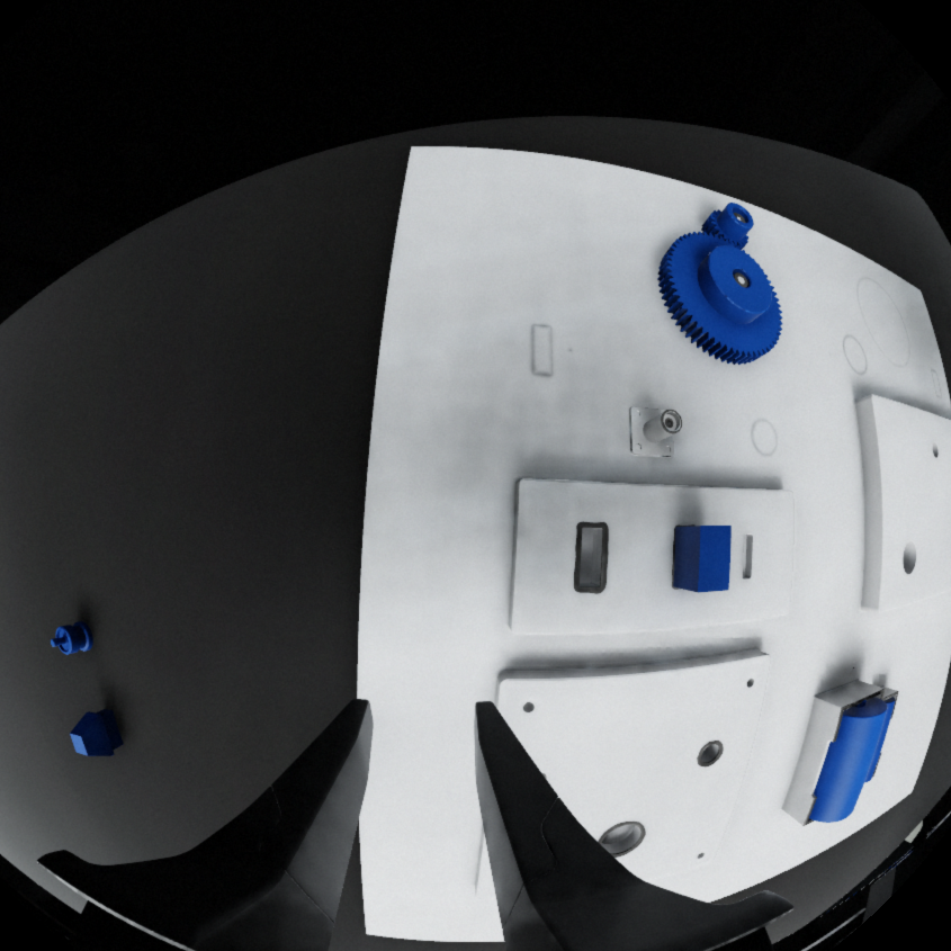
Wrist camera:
> Going 0.04 m along the direction the fingers point: short of the large blue gear at pixel (691, 262) still?
yep
> How far must I push the gripper forward so the fingertips line up with the surface at (694, 339)? Measure in m. Number only.
0.08
> Can you tell me the distance from the gripper's fingers to the blue block at pixel (98, 728)? Measure in m. Number only.
0.16
> Describe the move, relative to the hand, that would put the fingertips at the small blue gear at pixel (721, 222). Measure in m.
right: 0.13, then up: 0.15, then forward: 0.10
